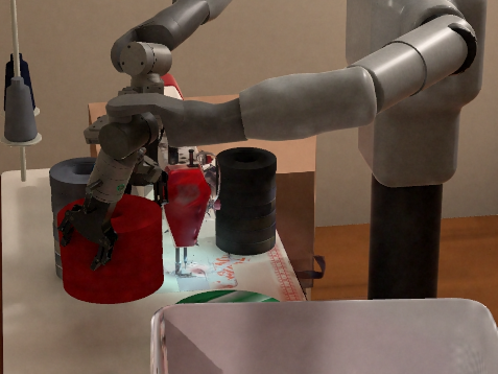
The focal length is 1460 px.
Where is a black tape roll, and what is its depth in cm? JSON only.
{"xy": [243, 184], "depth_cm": 267.1}
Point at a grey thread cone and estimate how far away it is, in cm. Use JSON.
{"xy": [23, 117], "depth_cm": 292.5}
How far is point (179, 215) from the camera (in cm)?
255.4
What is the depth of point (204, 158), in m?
2.604
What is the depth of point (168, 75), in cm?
300.8
